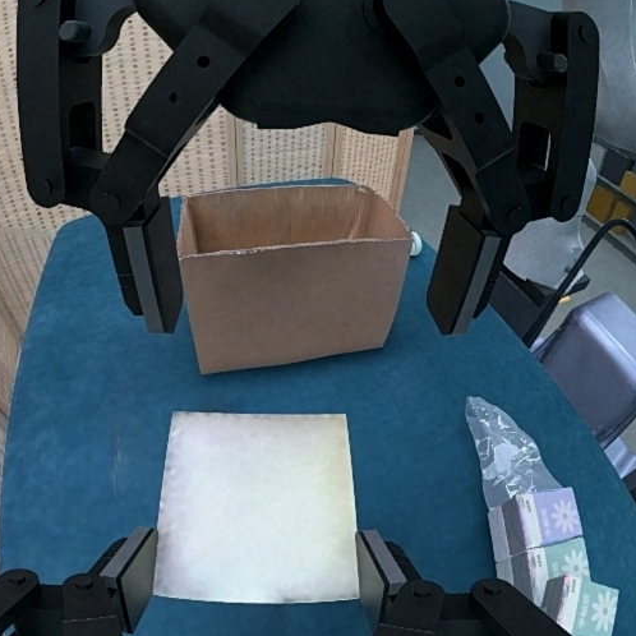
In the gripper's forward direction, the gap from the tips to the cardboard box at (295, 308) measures 0.24m.
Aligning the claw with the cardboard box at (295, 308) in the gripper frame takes 0.03m right and 0.12m up.
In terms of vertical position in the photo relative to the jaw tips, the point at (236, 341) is further up.
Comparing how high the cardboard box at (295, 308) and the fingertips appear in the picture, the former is higher.
